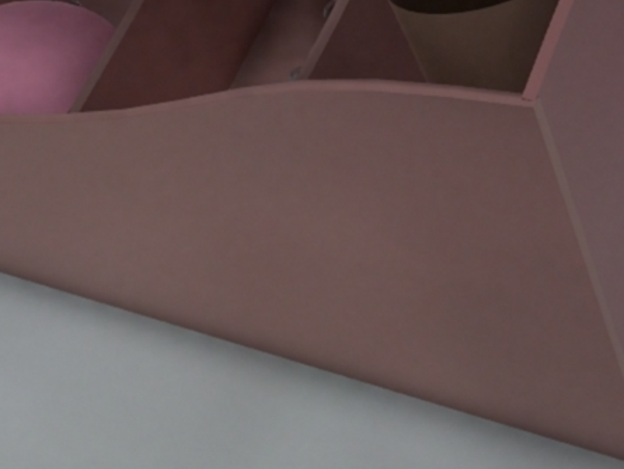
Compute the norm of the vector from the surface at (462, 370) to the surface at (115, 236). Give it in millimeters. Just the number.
66
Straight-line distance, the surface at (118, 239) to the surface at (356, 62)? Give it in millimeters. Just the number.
58
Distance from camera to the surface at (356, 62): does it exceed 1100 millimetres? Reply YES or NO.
NO.
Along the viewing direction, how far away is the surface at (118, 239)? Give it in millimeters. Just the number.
474
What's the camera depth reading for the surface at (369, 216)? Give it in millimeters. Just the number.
420
